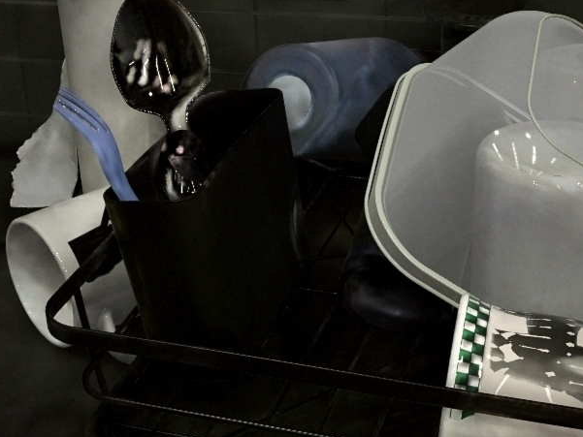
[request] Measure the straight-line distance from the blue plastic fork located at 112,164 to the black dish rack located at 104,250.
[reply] ~0.053 metres
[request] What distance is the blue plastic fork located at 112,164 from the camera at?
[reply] ~0.612 metres
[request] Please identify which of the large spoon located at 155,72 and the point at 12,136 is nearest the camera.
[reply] the large spoon located at 155,72
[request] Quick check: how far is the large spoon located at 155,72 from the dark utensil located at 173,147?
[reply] ~0.058 metres
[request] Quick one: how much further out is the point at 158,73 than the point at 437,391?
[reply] ~0.199 metres
